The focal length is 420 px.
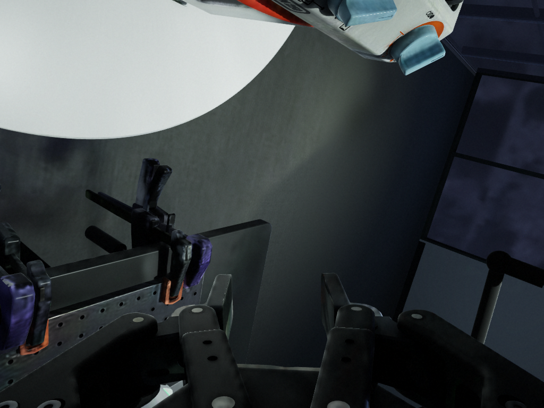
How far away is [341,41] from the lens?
0.36 metres

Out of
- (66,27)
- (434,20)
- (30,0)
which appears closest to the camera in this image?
(434,20)

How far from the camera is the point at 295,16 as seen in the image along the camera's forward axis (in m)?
0.36

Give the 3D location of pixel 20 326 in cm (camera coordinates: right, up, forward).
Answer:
(-23.9, -11.6, 40.3)

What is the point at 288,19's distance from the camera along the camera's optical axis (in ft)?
1.18

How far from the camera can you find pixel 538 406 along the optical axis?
96 mm

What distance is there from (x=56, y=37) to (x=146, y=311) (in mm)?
352

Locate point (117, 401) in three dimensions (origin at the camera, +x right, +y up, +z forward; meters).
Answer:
(-0.048, -0.061, 0.131)

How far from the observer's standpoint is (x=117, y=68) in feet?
1.78

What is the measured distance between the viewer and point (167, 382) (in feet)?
0.45

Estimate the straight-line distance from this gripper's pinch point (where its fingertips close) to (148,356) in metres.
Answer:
0.07

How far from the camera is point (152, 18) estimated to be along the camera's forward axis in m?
0.56

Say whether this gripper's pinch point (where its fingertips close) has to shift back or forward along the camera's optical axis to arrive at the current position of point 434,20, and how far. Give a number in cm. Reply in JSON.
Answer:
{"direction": "forward", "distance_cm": 16.9}

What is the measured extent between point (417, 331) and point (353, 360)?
0.118ft

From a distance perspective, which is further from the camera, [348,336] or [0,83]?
[0,83]

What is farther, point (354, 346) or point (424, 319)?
point (424, 319)

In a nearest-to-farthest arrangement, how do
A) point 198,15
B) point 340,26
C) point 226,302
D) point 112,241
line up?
1. point 226,302
2. point 340,26
3. point 198,15
4. point 112,241

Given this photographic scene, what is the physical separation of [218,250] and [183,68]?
28.1 cm

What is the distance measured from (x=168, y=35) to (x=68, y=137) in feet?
0.64

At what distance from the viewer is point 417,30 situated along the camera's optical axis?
360 mm

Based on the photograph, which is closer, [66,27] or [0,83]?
[0,83]

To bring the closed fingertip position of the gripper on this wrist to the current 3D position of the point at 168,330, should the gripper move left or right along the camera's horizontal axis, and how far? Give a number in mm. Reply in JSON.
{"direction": "left", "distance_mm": 35}

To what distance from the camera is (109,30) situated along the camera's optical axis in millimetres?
518

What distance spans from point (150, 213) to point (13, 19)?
0.28m

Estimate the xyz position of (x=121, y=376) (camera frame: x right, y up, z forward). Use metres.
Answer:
(-0.050, -0.057, 0.141)

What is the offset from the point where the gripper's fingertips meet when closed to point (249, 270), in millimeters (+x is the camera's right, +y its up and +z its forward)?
(-41, -77, 565)

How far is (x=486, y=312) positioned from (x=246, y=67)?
57.3 cm
